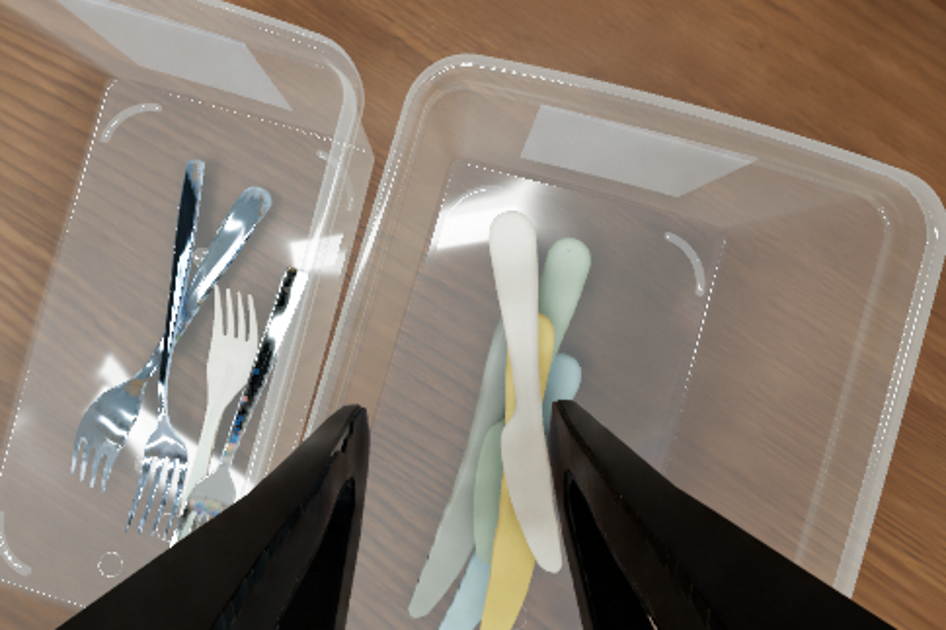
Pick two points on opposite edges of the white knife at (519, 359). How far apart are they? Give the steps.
Physical size ≈ 16.5 cm
Edges: (508, 210), (535, 557)
Apparent size = √((535 − 508)² + (557 − 210)²) = 348 px
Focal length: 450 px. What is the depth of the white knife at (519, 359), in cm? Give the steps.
Distance from the camera = focal length × physical size ÷ apparent size = 450 × 16.5 ÷ 348 = 21.3 cm
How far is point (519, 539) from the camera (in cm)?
22.3
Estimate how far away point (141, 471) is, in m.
0.247
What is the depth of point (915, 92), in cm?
24.4
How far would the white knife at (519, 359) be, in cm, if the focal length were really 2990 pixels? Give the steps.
Distance from the camera = focal length × physical size ÷ apparent size = 2990 × 16.5 ÷ 348 = 141.8 cm
